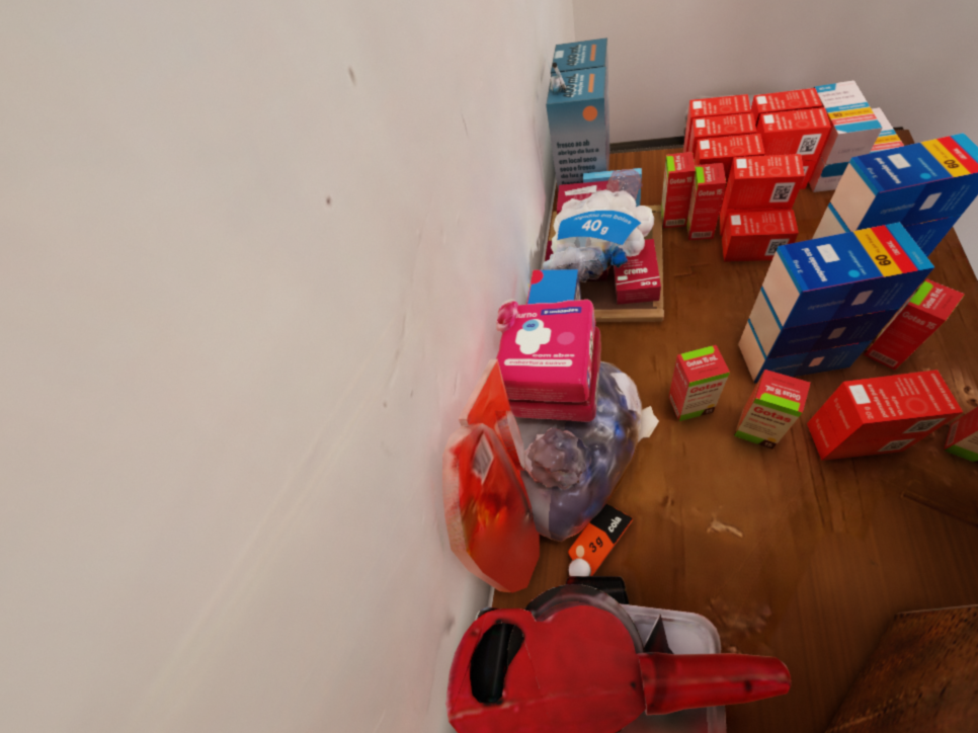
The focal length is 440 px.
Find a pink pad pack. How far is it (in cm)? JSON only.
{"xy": [561, 331], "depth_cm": 38.5}
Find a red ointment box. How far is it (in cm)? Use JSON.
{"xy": [766, 101], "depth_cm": 59.6}
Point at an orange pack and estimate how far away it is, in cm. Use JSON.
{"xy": [483, 479], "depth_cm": 32.6}
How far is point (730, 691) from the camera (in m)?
0.27
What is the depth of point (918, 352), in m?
0.48
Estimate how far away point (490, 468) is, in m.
0.33
